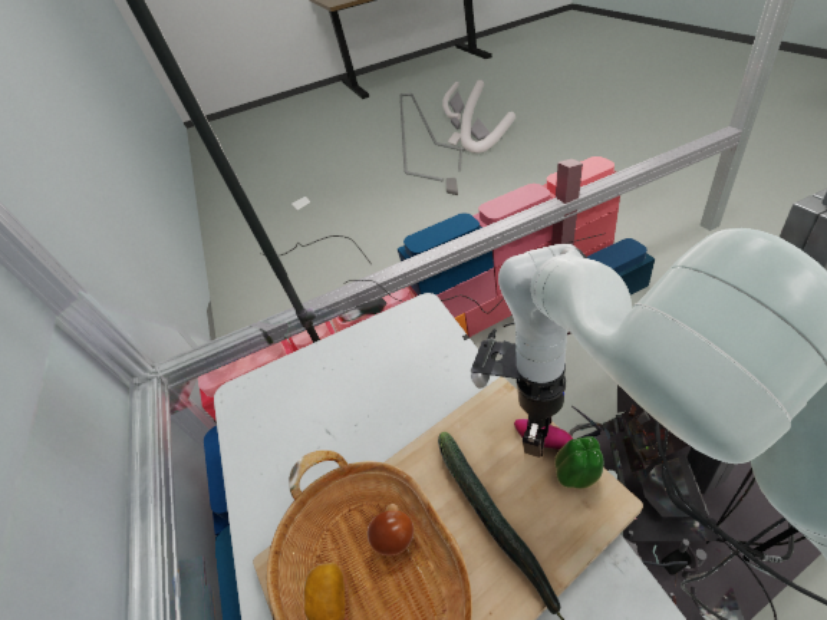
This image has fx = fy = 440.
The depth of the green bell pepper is 715 mm.
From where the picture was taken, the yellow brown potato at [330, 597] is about 644 mm away.
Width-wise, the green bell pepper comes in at 83 mm.
